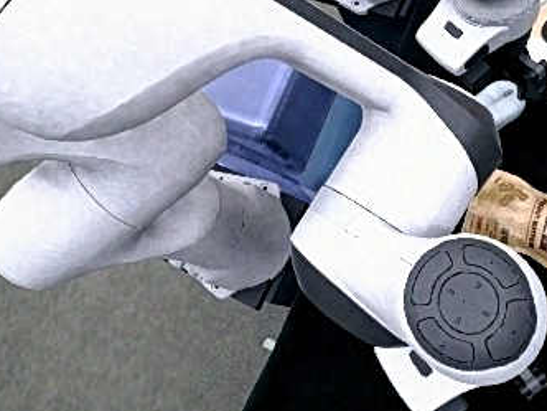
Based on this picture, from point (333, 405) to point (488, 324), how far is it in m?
0.539

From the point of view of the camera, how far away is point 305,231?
385 millimetres

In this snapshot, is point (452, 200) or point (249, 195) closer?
point (452, 200)

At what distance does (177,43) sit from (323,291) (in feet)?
0.598

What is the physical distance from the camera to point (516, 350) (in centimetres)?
29.5

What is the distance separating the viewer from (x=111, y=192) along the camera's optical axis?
530 millimetres

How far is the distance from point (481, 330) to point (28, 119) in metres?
0.250

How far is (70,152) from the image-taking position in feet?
1.589

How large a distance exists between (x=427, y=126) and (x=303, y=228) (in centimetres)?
10.8

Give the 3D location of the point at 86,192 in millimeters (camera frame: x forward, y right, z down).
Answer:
(532, -164, -14)

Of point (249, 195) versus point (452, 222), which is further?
point (249, 195)

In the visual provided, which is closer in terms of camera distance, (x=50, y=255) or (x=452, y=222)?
(x=452, y=222)

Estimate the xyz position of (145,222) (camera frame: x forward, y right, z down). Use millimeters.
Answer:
(572, -121, 14)

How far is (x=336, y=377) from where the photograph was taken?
799mm

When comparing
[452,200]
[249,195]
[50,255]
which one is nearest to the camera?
[452,200]

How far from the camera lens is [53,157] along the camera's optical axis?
0.484m

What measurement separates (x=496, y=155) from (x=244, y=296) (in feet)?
1.803

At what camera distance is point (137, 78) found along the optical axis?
276mm

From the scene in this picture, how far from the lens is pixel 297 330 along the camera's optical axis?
32.87 inches

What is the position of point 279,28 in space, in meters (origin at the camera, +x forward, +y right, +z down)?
(0.308, 0.003, -0.098)

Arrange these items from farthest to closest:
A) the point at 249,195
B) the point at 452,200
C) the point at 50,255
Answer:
the point at 249,195 → the point at 50,255 → the point at 452,200

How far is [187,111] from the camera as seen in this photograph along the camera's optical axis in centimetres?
52.5

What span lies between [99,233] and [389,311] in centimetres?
31.9
